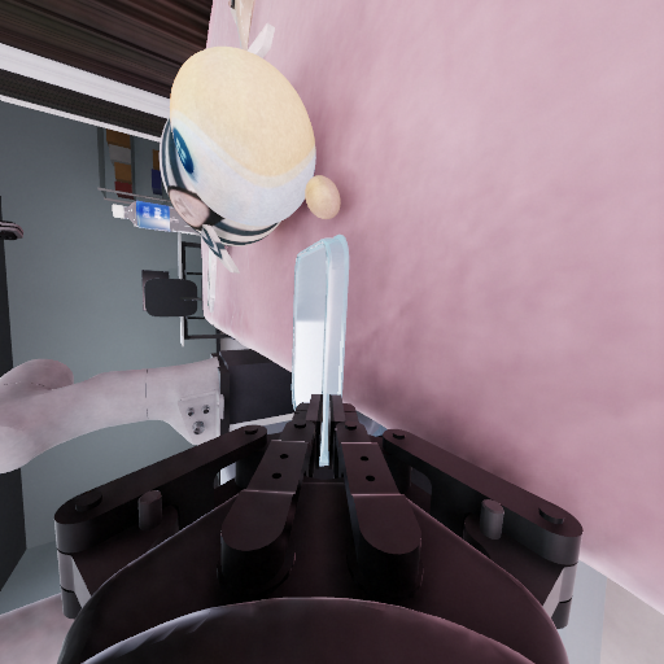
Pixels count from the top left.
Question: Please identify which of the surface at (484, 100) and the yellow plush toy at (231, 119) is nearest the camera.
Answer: surface at (484, 100)

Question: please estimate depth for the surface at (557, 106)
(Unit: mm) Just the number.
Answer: 81

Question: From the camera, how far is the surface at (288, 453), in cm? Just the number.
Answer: 8.3

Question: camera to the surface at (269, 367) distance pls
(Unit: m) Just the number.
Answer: 0.655

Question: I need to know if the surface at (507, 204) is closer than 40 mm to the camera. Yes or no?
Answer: no

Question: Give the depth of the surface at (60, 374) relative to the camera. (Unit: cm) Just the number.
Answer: 56.2

